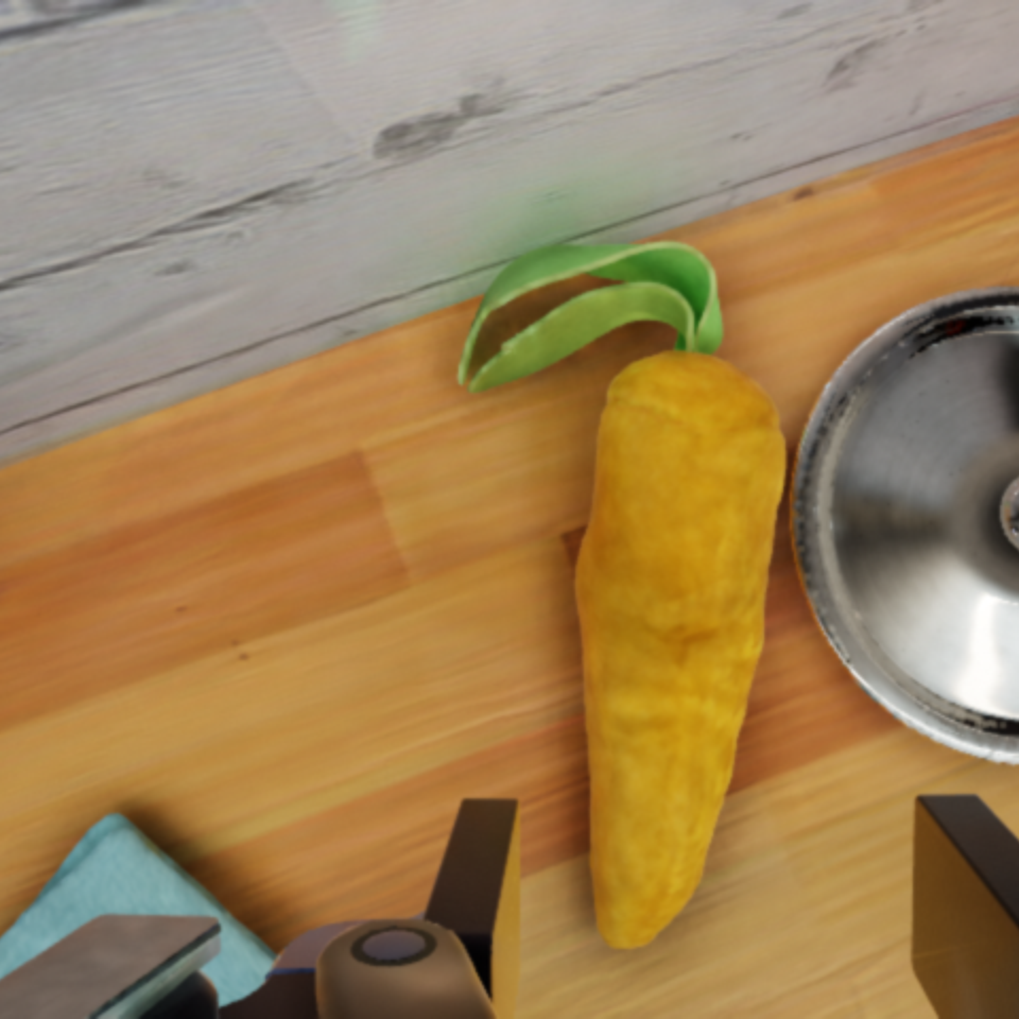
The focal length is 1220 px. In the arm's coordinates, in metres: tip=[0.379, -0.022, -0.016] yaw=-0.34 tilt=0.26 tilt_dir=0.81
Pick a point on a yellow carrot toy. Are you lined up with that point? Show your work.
Yellow carrot toy: at (688, 669)
Where the gripper would land: (636, 822)
Error right in the image ≈ 0.009 m
Error up in the image ≈ 0.026 m
Image right, in the arm's axes = (cos(yaw), sin(yaw)) = (cos(-0.34), sin(-0.34)) = (0.943, -0.333)
Image up, in the arm's axes = (-sin(yaw), cos(yaw)) = (0.333, 0.943)
Move = error right × image right + error up × image up = 0.009 × (0.943, -0.333) + 0.026 × (0.333, 0.943) = (0.017, 0.022) m
Goal = tip + move = (0.379, -0.022) + (0.017, 0.022) = (0.396, 0.000) m
Distance to move = √(0.017² + 0.022²) = 0.028 m
Lined up (within 0.02 m)? 0.028 ≥ 0.02, so no
